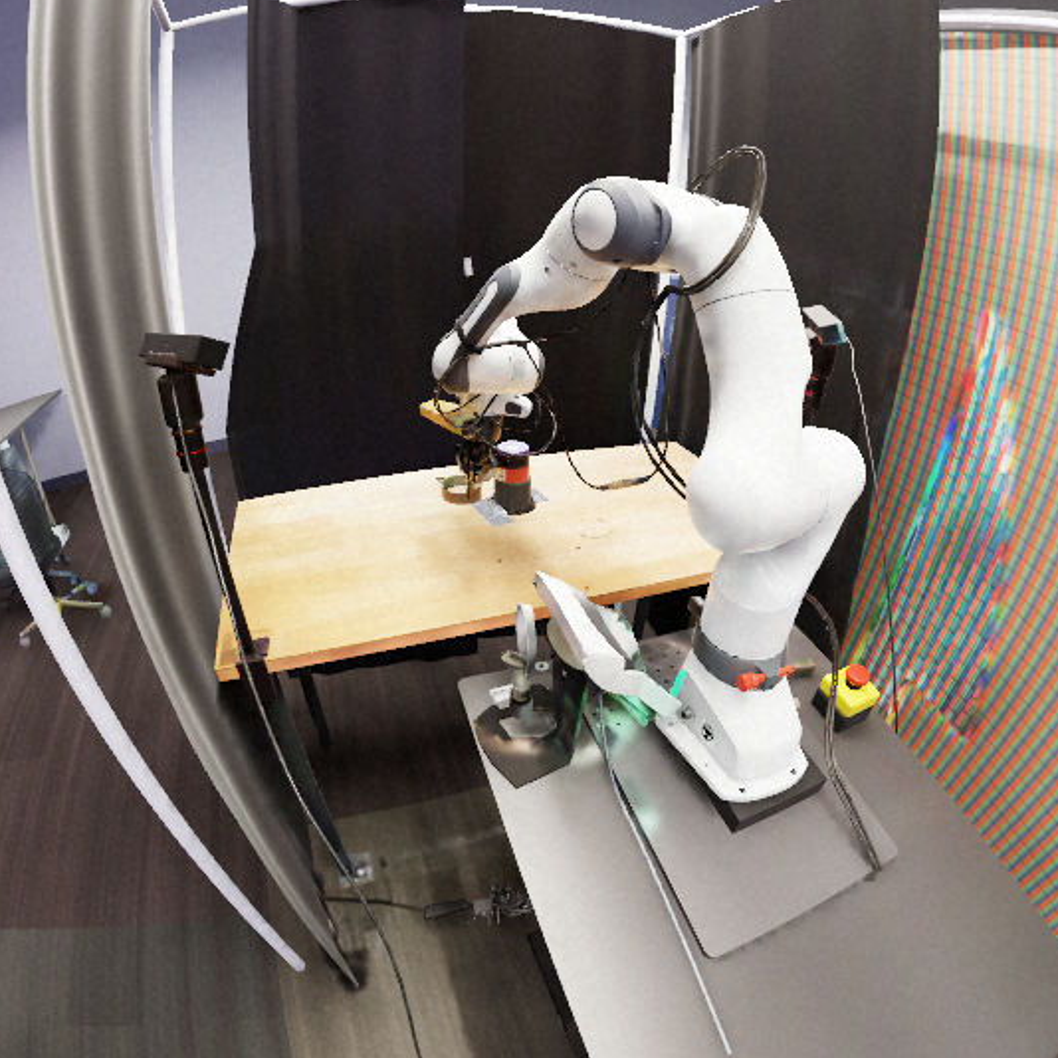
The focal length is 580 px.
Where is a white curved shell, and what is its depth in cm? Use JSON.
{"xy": [583, 631], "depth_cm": 60.2}
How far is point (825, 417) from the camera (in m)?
1.066
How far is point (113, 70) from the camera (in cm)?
44.1
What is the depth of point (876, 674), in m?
1.290
